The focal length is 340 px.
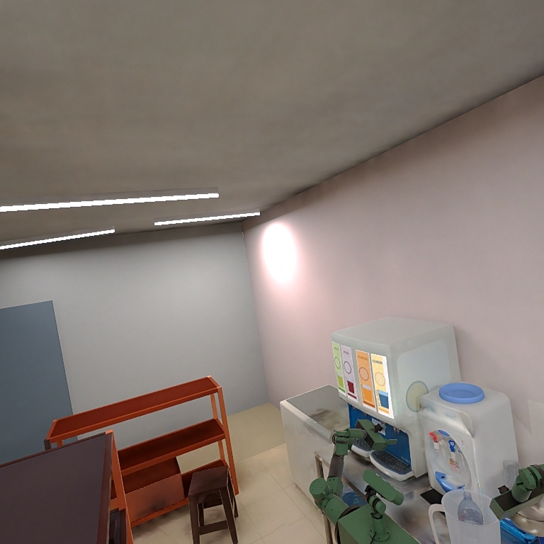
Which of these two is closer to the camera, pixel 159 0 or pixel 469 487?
pixel 159 0

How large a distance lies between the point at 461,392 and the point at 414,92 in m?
1.482

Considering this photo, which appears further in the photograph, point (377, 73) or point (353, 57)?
point (377, 73)

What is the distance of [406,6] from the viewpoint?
90.0 centimetres

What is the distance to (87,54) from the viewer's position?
0.897m

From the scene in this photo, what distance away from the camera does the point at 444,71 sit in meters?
1.301

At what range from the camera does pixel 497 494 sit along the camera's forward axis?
64.59 inches

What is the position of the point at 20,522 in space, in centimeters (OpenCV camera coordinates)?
(-95.0, 94.4, 129.8)

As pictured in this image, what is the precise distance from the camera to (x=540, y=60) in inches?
52.67

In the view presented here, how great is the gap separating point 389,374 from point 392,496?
0.769 metres

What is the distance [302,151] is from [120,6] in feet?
4.575

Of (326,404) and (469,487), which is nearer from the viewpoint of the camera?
(469,487)

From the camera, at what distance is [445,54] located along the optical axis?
1.177 metres

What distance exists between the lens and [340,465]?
170.3 cm

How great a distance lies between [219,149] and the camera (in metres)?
1.781

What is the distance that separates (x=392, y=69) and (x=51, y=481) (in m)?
2.207

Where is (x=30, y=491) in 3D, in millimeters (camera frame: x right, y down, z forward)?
(-1050, 951, 1494)

